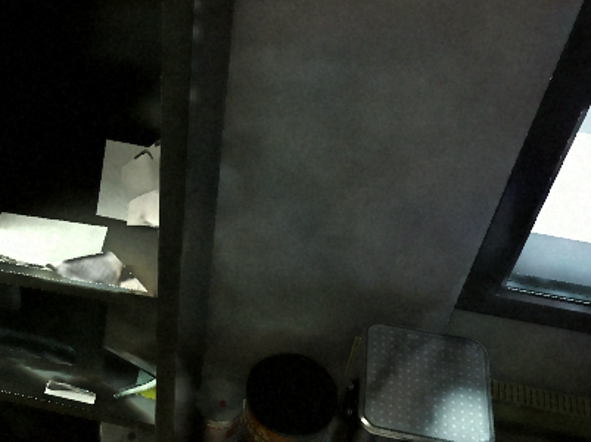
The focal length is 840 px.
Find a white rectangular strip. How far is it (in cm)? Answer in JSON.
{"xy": [59, 391], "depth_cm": 132.6}
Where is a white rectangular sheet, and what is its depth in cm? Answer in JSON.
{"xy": [34, 246], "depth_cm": 114.4}
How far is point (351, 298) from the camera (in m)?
1.484
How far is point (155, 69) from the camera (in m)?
1.220
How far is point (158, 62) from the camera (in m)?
1.210
